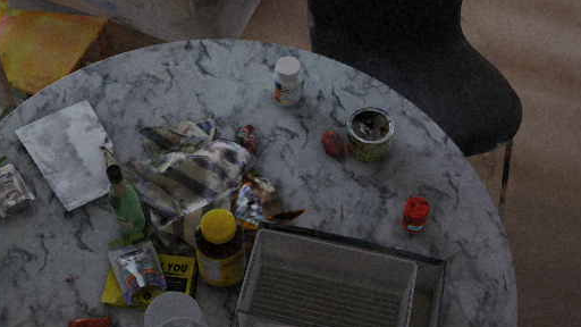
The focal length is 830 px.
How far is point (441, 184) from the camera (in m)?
1.531
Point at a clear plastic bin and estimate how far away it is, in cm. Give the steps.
Position in the image: (333, 308)
Edge pixels: (242, 283), (409, 320)
Apparent span = √((409 - 242)² + (320 - 283)²) = 171 px
Actual span ≈ 26.9 cm
Depth = focal length × actual span / apparent span = 830 × 26.9 / 171 = 130.6 cm
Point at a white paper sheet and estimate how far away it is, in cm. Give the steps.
Position in the image: (69, 140)
Edge pixels: (42, 172), (107, 135)
Apparent span = √((107 - 42)² + (172 - 135)²) = 75 px
Actual span ≈ 14.1 cm
Depth = focal length × actual span / apparent span = 830 × 14.1 / 75 = 156.0 cm
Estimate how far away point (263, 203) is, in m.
1.473
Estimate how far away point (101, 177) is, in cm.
154.1
